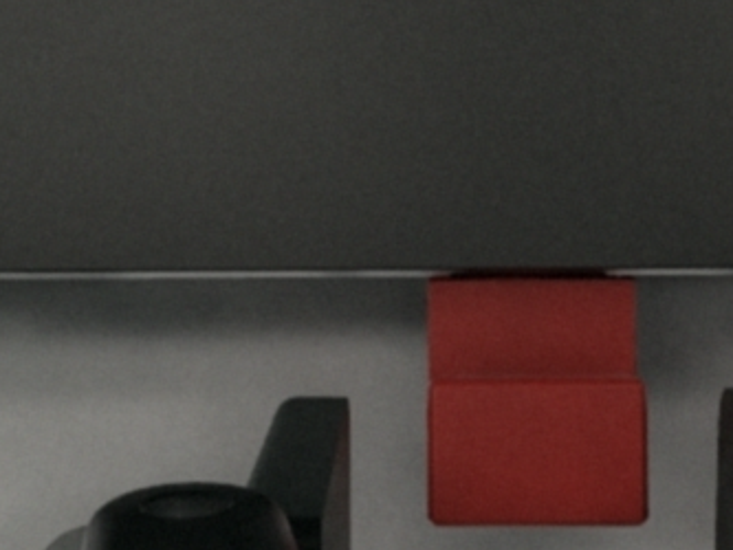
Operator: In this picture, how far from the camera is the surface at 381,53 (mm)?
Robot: Around 124 mm.
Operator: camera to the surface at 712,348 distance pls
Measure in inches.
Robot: Around 6.3 in.
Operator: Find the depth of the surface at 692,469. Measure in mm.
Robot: Around 160 mm.
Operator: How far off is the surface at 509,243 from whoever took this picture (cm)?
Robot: Around 12.4 cm.
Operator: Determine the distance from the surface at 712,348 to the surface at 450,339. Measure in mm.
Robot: Around 44 mm.
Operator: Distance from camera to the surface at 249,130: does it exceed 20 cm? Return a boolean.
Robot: False
